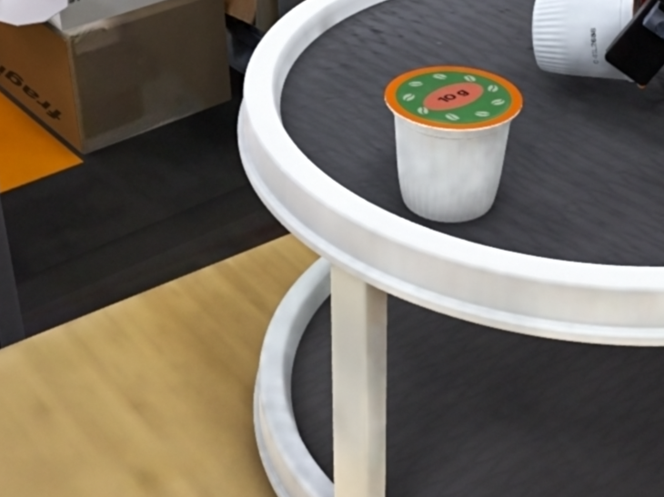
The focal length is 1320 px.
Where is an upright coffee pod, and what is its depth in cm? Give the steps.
Pixel: (440, 119)
Endpoints: (453, 67), (453, 222)
Size in pixels = 222 − 67 = 155 px
True size ≈ 5.9 cm
Distance = focal length × true size ÷ size in pixels = 1320 × 5.9 ÷ 155 = 50.2 cm
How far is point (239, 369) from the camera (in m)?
0.68
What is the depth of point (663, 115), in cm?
56.6
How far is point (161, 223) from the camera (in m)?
2.26
